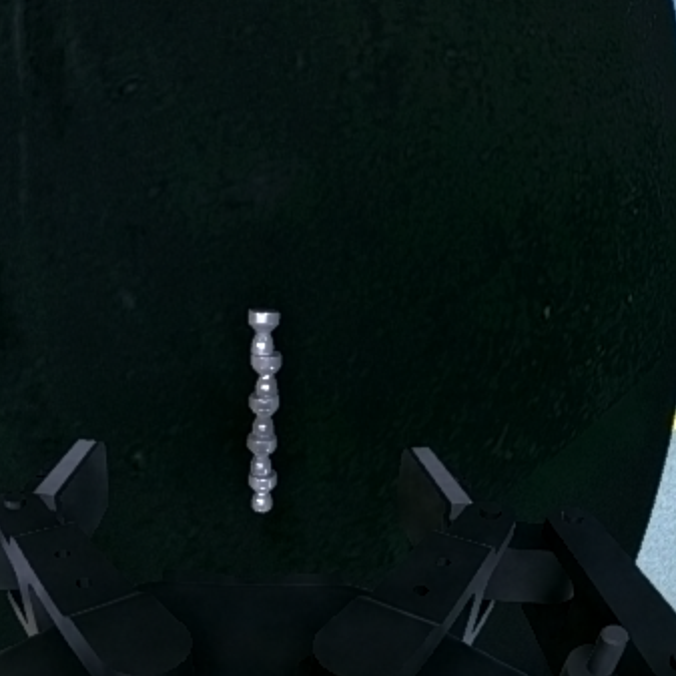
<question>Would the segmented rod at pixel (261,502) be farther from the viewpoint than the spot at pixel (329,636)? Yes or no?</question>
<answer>Yes.</answer>
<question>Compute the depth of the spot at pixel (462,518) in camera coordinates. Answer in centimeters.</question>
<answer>10.4cm.</answer>
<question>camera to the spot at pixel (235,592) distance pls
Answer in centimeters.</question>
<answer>7.7cm.</answer>
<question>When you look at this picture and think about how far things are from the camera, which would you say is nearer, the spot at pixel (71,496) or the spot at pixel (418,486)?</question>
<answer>The spot at pixel (71,496).</answer>
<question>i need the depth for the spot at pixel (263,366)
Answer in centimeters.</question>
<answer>18.4cm.</answer>
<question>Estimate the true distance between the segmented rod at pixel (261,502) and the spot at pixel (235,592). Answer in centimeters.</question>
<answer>12.1cm.</answer>
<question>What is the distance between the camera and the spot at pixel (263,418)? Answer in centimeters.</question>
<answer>19.1cm.</answer>
